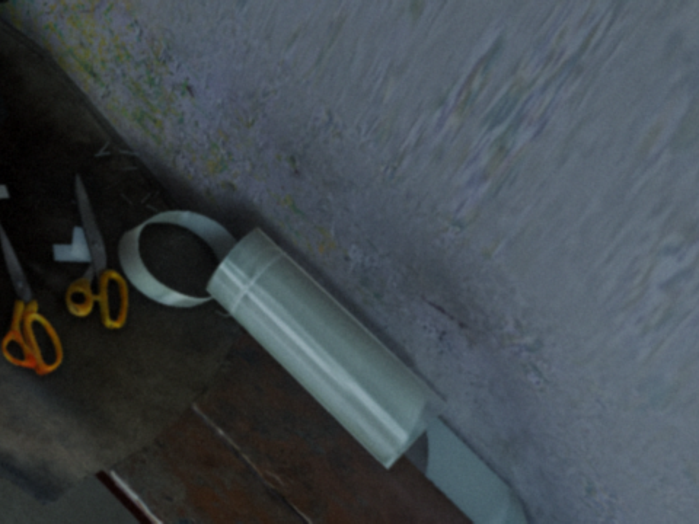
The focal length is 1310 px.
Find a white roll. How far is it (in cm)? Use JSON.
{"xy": [303, 331], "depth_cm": 169.8}
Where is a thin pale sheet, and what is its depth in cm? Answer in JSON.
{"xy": [456, 459], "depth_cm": 173.9}
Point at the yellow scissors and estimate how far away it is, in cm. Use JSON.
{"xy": [32, 358], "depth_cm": 162.5}
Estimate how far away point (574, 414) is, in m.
1.595
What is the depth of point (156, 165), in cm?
191.7
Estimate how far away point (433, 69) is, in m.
1.508
